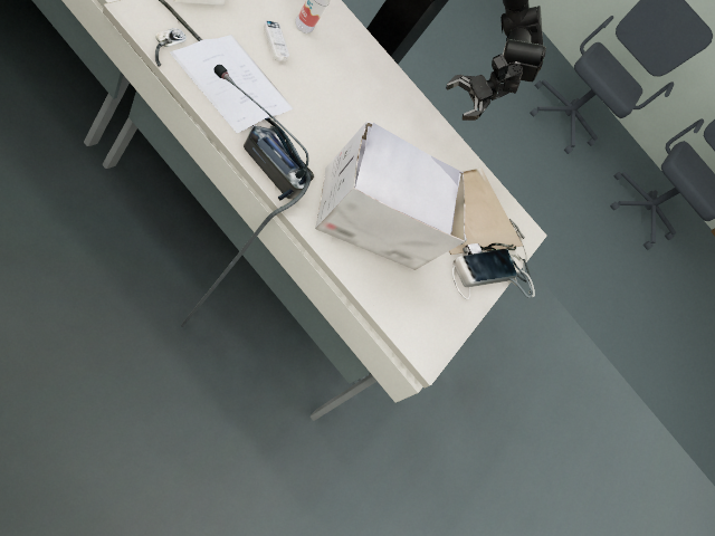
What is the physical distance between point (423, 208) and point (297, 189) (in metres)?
0.328

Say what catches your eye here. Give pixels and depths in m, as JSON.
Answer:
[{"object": "clear water bottle", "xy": [310, 11], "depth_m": 1.742}, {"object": "white box", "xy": [389, 211], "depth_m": 1.362}]

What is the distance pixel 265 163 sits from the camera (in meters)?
1.454

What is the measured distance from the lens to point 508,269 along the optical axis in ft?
5.776

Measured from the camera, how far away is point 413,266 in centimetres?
158.3

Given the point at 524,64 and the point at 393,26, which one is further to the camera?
the point at 393,26

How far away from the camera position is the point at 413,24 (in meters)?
2.101

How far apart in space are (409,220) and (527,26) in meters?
0.945

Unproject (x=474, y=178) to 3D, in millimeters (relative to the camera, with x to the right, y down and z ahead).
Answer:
(401, -310, 1933)

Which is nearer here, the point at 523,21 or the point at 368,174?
the point at 368,174

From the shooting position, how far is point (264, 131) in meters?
1.507

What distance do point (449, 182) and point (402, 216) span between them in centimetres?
21.7

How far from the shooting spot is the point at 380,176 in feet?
4.577

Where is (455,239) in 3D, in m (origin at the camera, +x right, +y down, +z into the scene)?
(0.248, -0.072, 1.425)

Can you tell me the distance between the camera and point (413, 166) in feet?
4.778

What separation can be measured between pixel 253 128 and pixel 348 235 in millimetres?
375

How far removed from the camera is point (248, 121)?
1.515 metres

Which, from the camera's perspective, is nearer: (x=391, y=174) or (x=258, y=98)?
(x=391, y=174)
